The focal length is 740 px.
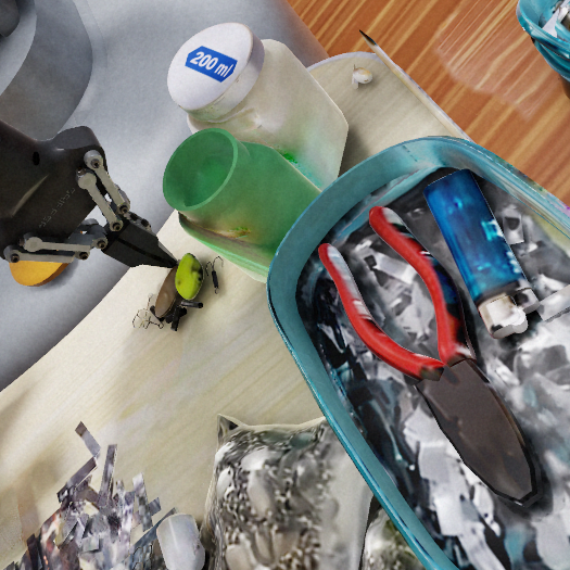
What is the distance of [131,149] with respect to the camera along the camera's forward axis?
629 millimetres

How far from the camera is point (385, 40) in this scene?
88.5 cm

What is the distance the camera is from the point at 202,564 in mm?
420

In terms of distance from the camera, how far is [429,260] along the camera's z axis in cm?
34.5

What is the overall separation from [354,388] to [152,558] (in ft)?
0.61

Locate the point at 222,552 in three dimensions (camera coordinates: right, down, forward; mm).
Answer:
(-33, 138, 387)

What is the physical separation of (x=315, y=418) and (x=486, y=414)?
0.443 feet

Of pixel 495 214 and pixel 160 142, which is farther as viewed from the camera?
pixel 160 142

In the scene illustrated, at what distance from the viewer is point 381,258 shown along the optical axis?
37.2 cm

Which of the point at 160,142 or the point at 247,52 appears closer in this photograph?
the point at 247,52

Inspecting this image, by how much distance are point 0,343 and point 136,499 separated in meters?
0.26

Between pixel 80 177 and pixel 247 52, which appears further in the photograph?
pixel 80 177

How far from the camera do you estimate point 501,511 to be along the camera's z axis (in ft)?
0.98

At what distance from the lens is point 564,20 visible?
64.9 cm

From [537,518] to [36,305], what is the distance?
1.587 ft

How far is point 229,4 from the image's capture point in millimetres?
656

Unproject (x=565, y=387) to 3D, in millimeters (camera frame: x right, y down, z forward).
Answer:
(113, 41, 301)
